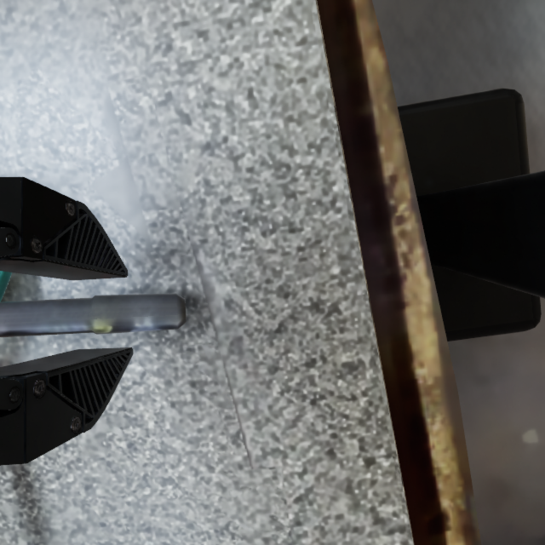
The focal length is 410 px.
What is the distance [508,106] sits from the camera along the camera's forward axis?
0.917 meters

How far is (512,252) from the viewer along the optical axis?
20.91 inches

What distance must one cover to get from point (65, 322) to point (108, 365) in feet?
0.134

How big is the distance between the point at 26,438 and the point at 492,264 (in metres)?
0.612

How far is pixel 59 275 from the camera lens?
0.169 m

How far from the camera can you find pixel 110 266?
0.573 ft

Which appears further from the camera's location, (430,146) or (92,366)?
(430,146)

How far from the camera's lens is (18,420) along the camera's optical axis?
0.113m

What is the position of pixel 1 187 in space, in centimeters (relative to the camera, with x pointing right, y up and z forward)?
(-7.4, 2.3, 11.2)

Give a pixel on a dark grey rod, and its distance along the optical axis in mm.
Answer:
(74,309), 190 mm

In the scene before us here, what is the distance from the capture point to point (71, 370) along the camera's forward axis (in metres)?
0.139

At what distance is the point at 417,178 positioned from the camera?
3.099ft

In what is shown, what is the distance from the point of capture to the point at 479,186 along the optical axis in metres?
0.606

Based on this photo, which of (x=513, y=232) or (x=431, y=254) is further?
(x=431, y=254)

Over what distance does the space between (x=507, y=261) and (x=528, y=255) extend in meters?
0.050

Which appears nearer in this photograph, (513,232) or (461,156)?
(513,232)

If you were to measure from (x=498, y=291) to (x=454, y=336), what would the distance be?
0.479ft

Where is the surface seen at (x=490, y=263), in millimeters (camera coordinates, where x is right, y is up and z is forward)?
(315, 13, 597)
